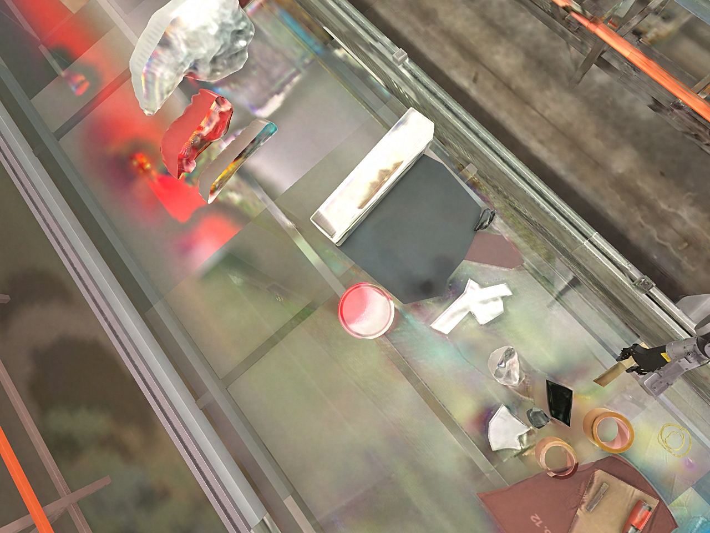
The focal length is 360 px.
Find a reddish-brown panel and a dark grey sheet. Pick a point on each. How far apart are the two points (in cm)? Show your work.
Reddish-brown panel: at (481, 250), depth: about 117.3 cm
Dark grey sheet: at (415, 219), depth: about 122.0 cm
Difference in the image plane: about 22.9 cm
Depth difference = 122.0 - 117.3 = 4.7 cm
Straight-line distance = sqrt(difference in the image plane^2 + depth difference^2) = sqrt(22.9^2 + 4.7^2) = 23.4 cm
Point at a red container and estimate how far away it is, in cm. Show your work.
Position in the image: (368, 306)
Opposite edges: (337, 310), (394, 310)
Size in pixels = 394 - 337 = 57 px
Actual size: about 15.5 cm
Depth = focal length * actual size / size in pixels = 360 * 15.5 / 57 = 97.9 cm
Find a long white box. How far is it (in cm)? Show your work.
Position in the image: (335, 219)
Opposite edges: (323, 233), (427, 118)
Size in pixels = sqrt((427 - 323)^2 + (233 - 118)^2) = 155 px
Actual size: about 48.4 cm
Depth = focal length * actual size / size in pixels = 360 * 48.4 / 155 = 112.4 cm
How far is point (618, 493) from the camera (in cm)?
100.9
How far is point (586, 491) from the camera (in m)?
1.021
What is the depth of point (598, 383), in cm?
103.3
